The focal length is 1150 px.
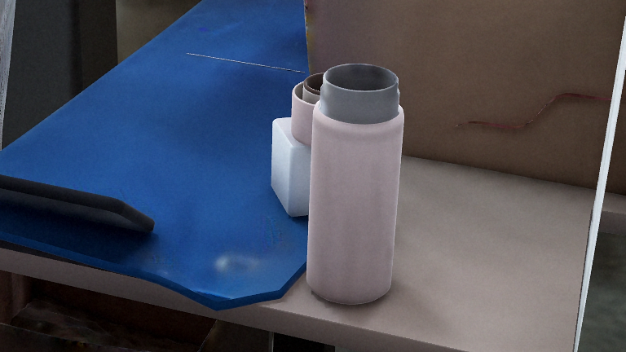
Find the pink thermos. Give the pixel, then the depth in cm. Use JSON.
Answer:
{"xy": [354, 114], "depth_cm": 74.9}

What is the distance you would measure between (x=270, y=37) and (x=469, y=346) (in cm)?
59.3

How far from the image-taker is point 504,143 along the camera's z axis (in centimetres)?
99.9

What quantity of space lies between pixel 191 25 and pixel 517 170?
46.8 centimetres

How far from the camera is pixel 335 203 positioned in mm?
777

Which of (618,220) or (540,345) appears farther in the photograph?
(618,220)

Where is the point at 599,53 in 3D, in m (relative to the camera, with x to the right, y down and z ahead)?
(0.234, -0.100, 0.936)

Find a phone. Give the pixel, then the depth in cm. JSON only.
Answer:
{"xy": [15, 195], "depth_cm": 84.9}

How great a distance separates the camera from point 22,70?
1.770 metres

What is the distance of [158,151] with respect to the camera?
1008mm

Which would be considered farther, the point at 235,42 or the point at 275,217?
the point at 235,42

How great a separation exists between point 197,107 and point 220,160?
0.379ft

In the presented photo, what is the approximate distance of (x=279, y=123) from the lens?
91.9 centimetres

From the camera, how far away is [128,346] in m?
1.641

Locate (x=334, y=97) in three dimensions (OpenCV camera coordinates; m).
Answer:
(0.014, -0.052, 0.752)

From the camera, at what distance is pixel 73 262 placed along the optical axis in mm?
851

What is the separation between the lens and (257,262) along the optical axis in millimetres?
847

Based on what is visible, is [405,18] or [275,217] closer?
[275,217]

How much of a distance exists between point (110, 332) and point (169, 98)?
2.114ft
